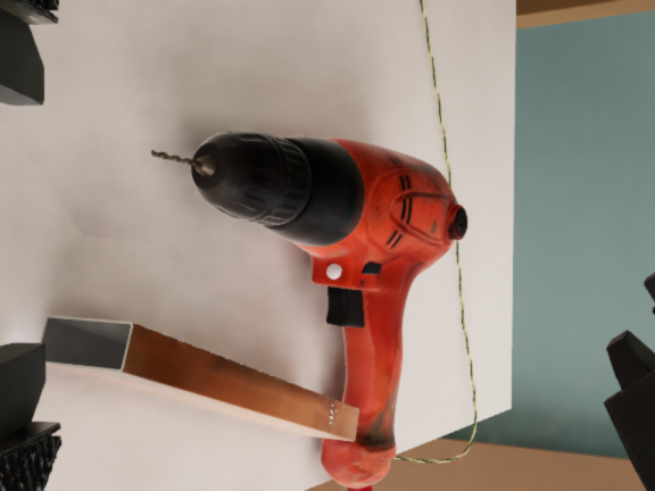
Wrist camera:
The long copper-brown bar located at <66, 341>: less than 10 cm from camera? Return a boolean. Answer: false
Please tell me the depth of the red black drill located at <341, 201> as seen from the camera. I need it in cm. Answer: 40.1 cm
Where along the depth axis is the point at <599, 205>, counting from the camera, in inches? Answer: 57.1 in
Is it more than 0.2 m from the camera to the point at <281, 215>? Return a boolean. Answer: true
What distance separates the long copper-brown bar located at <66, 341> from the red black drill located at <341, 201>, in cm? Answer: 15.3 cm
